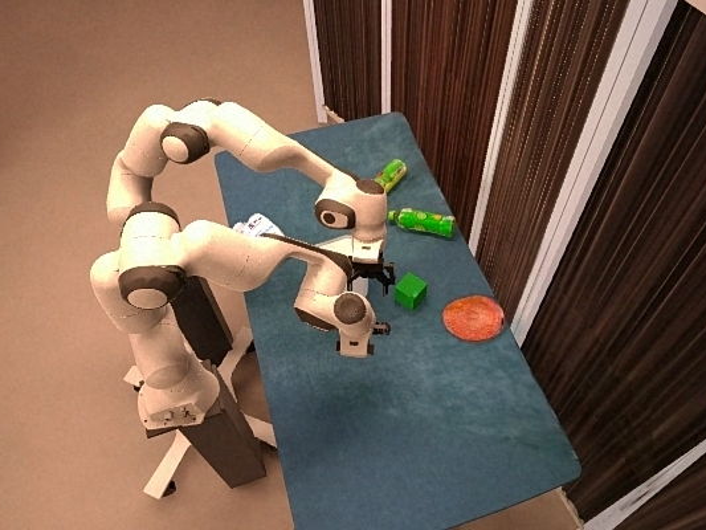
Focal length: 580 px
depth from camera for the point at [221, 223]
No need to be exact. 292 cm or so.
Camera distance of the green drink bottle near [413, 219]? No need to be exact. It's 189 cm away.
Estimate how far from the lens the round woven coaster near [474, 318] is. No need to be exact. Somewhere near 173 cm.
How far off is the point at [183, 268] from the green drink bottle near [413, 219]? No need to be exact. About 97 cm apart.
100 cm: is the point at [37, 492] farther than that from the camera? yes
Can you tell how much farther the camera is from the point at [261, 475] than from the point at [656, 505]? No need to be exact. 72 cm.
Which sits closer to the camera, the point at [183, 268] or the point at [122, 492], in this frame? That's the point at [183, 268].
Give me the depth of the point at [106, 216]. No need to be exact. About 298 cm from the camera.
